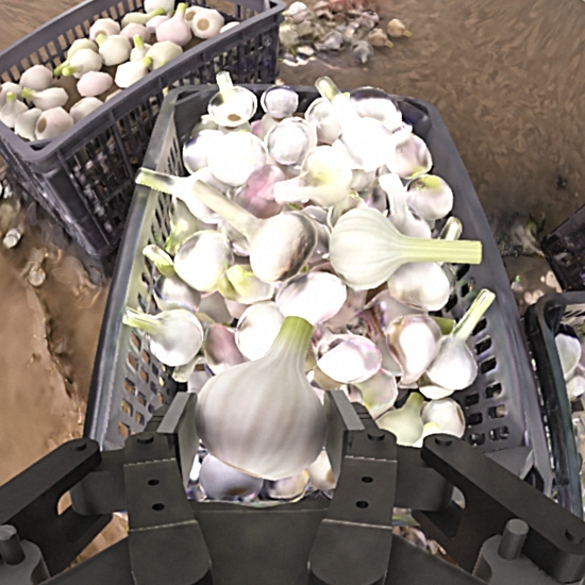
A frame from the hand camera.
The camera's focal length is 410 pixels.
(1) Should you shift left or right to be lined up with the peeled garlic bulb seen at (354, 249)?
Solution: Easy: right.
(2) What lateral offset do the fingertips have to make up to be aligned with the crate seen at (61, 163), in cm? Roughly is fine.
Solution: I'd say 22cm to the left.
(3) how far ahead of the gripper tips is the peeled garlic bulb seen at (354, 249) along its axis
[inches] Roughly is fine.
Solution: 5in more.
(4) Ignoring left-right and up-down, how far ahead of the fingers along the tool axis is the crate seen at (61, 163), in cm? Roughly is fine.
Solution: Approximately 28cm.
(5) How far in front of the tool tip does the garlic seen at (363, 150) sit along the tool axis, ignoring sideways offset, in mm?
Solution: Estimated 191mm.
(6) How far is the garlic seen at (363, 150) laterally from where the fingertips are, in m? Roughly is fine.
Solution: 0.08m to the right.
